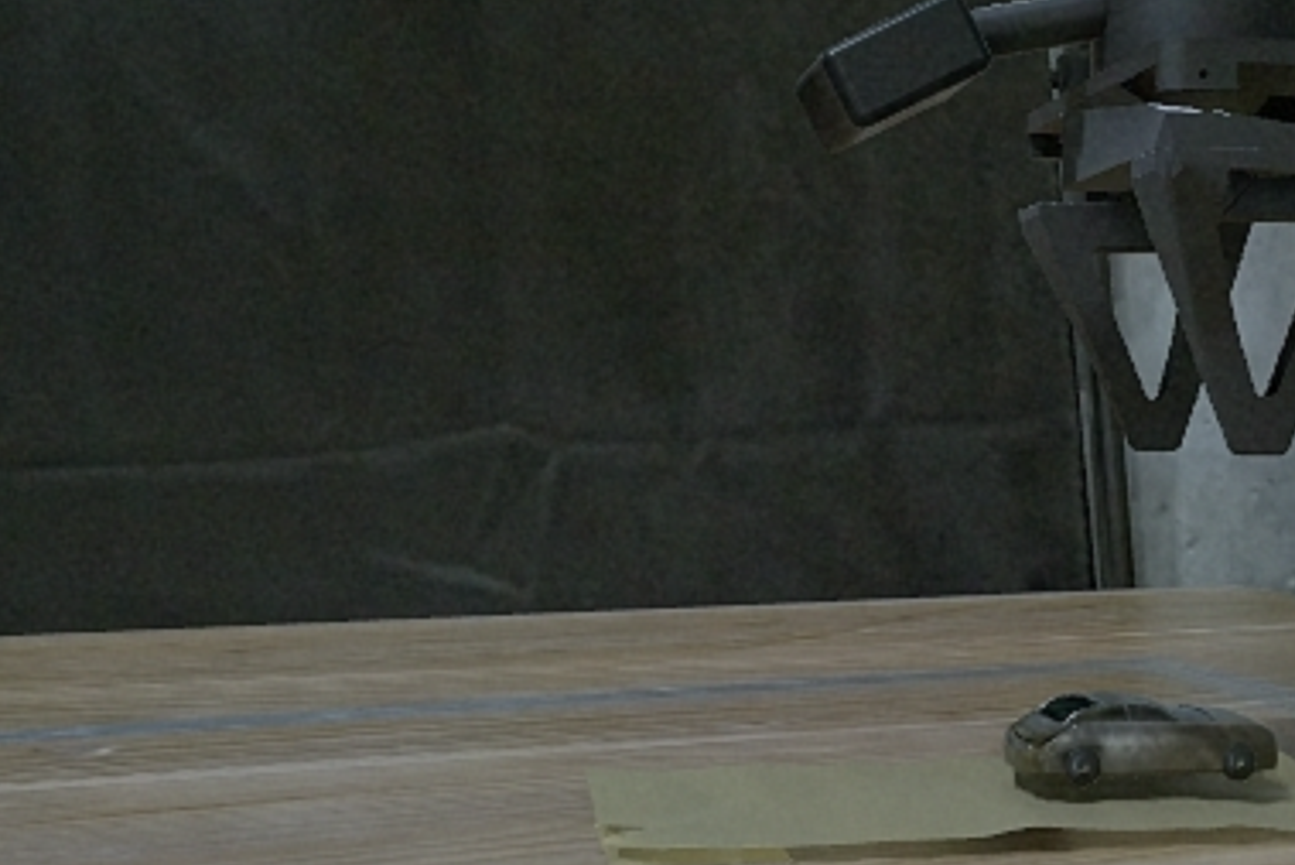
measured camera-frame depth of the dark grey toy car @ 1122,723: 40.7 centimeters.
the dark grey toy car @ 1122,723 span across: 2.1 centimeters.
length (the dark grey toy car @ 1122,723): 7.3 centimeters.
